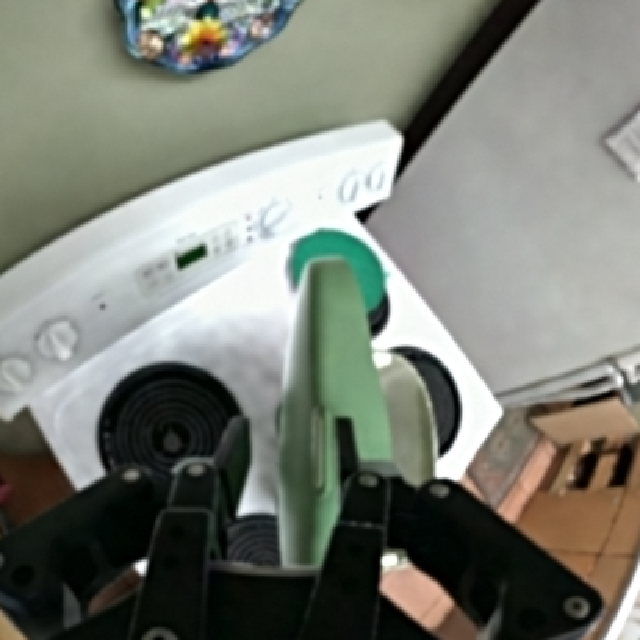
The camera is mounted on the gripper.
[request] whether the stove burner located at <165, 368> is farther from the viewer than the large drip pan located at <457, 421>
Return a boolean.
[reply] false
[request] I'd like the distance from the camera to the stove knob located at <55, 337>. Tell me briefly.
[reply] 321mm or so.
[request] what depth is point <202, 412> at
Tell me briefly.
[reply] The camera is 535mm from point <202, 412>.
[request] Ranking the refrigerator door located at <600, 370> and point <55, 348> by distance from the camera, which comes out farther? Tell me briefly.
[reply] Farther: the refrigerator door located at <600, 370>
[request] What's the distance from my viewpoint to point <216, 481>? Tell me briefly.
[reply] Roughly 88mm.
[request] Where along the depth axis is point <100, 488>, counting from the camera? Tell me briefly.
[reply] 76mm, roughly.
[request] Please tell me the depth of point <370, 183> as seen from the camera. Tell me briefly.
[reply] Roughly 605mm.
